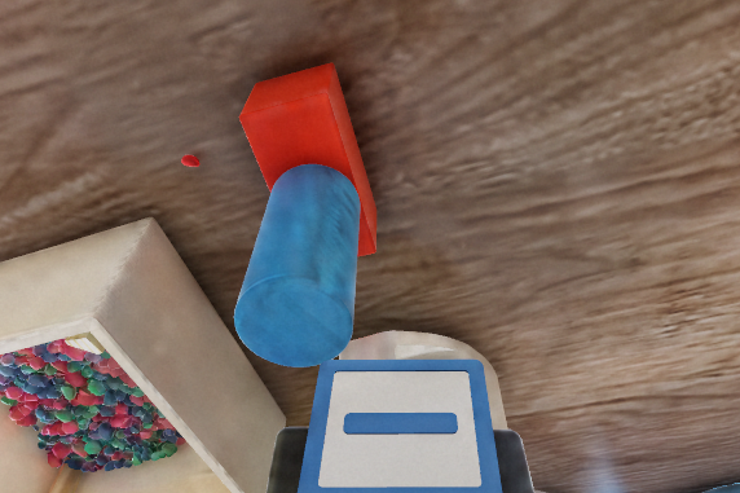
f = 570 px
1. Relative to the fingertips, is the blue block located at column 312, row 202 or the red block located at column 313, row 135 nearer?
the blue block
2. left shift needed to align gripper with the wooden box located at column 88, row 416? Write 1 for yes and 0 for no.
1
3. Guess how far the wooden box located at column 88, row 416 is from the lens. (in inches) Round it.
11 in
